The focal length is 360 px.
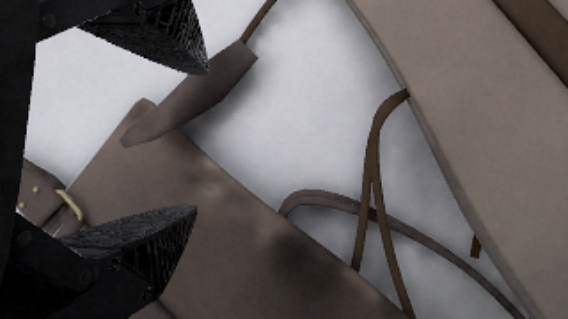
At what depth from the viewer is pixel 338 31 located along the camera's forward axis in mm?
292

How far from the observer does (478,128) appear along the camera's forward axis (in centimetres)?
21.4

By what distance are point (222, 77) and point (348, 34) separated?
10.8 cm

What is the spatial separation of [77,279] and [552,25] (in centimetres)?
28.1

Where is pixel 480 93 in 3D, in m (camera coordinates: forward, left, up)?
(0.218, -0.131, 0.044)

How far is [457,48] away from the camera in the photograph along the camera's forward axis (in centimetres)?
22.7

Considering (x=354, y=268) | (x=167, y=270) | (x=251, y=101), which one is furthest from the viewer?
(x=251, y=101)

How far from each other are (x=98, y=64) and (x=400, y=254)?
11.48 inches

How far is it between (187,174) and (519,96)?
0.781ft

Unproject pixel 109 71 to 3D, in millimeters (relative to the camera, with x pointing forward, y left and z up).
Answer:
(325, 138, 76)

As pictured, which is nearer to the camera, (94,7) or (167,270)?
(94,7)

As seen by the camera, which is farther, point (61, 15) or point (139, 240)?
point (139, 240)

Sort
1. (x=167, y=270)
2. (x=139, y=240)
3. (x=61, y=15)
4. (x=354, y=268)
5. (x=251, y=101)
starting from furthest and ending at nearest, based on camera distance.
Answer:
(x=251, y=101), (x=354, y=268), (x=167, y=270), (x=139, y=240), (x=61, y=15)

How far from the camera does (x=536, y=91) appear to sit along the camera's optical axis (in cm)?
20.8

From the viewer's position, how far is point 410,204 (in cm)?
28.4

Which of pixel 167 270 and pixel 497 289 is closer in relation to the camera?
pixel 167 270

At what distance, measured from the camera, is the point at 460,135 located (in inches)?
8.53

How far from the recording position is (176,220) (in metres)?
0.17

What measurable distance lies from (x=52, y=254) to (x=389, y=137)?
234 millimetres

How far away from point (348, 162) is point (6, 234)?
23.8 centimetres

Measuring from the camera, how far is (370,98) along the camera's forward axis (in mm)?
288

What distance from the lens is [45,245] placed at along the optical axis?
105mm

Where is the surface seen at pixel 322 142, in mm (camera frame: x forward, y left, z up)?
(296, -35, 16)
